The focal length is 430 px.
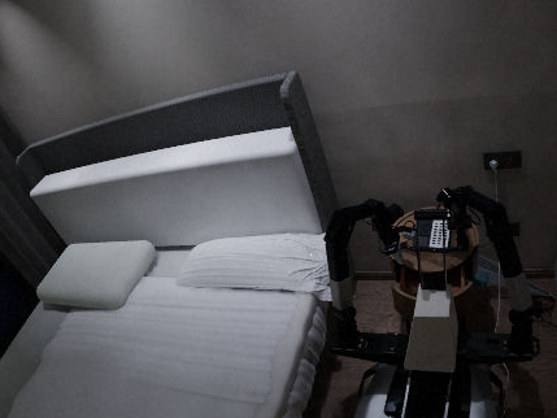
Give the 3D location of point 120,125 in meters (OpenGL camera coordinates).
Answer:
(-0.798, 0.440, -2.052)

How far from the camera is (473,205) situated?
4.464 ft

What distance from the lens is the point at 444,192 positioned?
150.7cm

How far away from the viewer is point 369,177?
1961mm

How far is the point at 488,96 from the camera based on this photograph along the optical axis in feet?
5.030

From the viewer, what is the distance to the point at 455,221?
4.937 ft

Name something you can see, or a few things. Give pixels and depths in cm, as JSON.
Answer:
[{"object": "white bedding", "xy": [273, 261], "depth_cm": 182.8}, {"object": "wall socket", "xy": [507, 155], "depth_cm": 165.7}]

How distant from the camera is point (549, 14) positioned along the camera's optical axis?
4.069ft

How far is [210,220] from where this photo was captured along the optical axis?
6.709 ft

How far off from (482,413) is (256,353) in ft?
2.998

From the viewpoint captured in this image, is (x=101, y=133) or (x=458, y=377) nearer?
(x=458, y=377)

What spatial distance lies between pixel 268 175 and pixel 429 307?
0.834 meters

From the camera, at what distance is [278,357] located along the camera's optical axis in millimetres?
1521

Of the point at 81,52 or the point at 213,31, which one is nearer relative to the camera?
the point at 213,31

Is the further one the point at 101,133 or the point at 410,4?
the point at 101,133

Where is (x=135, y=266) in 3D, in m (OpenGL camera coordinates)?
(-0.731, -0.292, -2.089)

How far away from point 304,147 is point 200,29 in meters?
0.666

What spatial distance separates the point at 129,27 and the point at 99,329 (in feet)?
4.736
